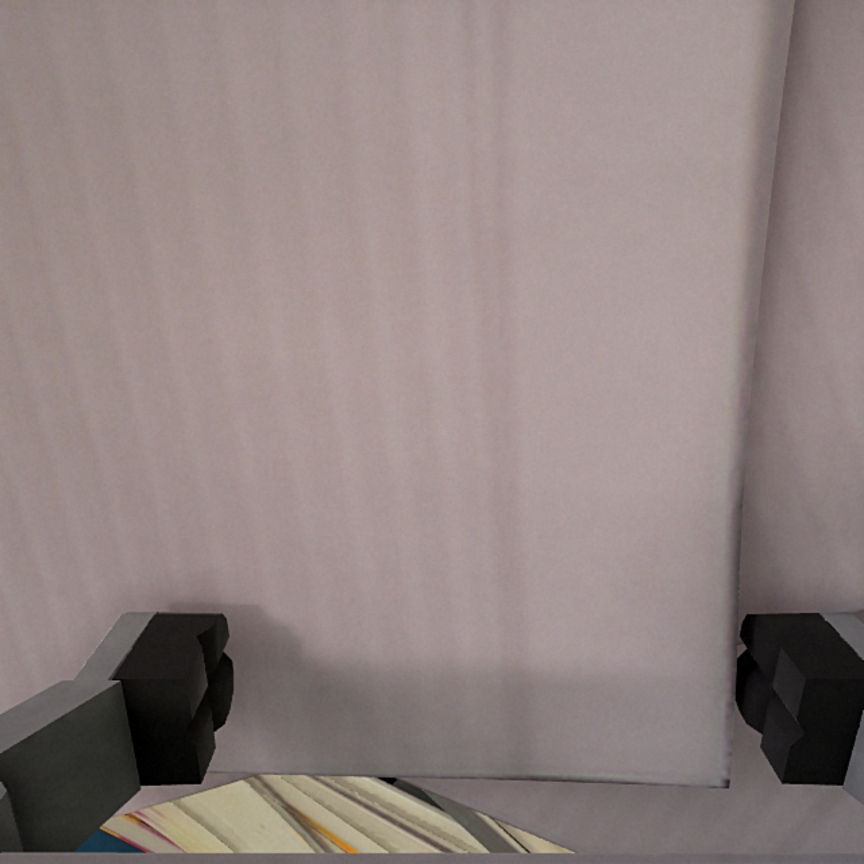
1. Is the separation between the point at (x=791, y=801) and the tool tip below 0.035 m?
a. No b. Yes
a
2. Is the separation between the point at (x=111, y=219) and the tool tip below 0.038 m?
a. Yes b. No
b
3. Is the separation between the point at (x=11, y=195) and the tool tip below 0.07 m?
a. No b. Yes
a
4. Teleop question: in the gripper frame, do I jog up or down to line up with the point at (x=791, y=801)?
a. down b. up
a
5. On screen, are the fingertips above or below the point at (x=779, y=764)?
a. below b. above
b
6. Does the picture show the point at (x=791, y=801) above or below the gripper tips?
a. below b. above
a
